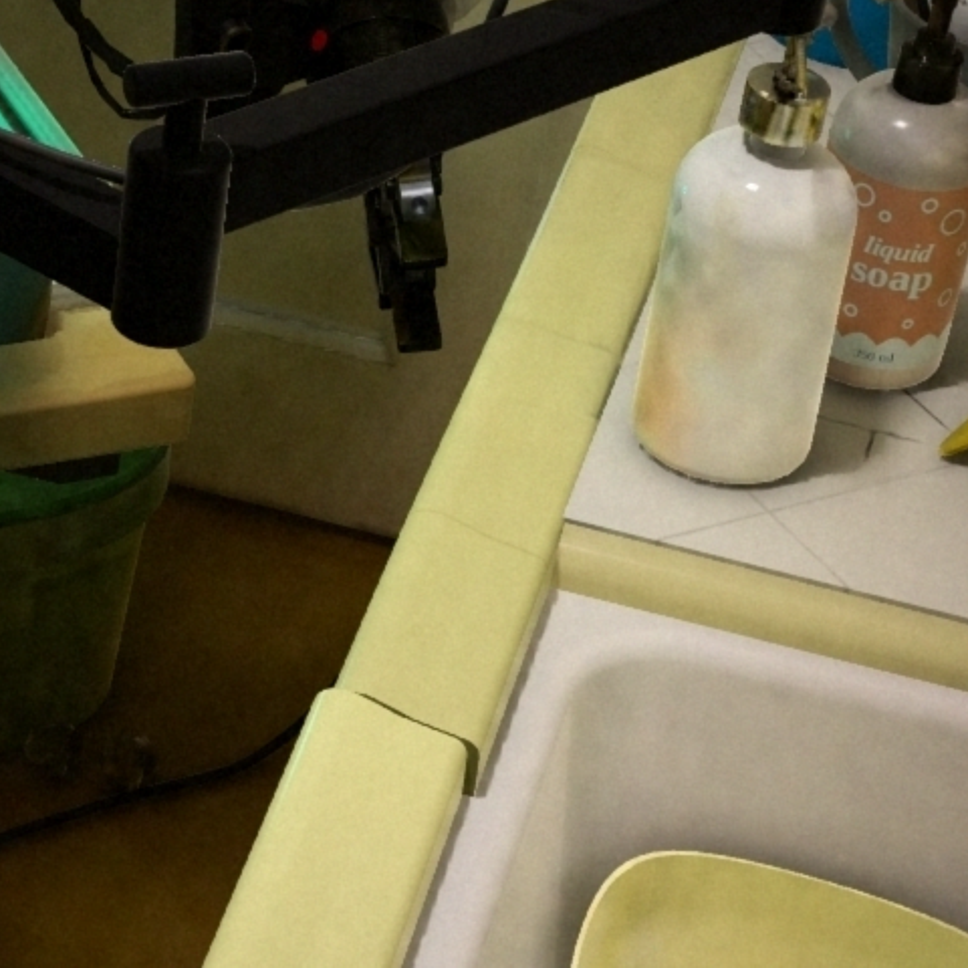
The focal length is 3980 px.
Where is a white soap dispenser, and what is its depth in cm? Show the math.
Location: (747, 319)
Edge pixels: (653, 289), (834, 325)
Apparent size = √((834 − 653)² + (325 − 289)²) = 185 px
Physical size ≈ 7.3 cm
Distance from the camera = focal length × physical size ÷ apparent size = 3980 × 7.3 ÷ 185 = 157.0 cm
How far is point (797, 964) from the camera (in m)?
1.58
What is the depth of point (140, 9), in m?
2.93
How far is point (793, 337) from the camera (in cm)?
156.4
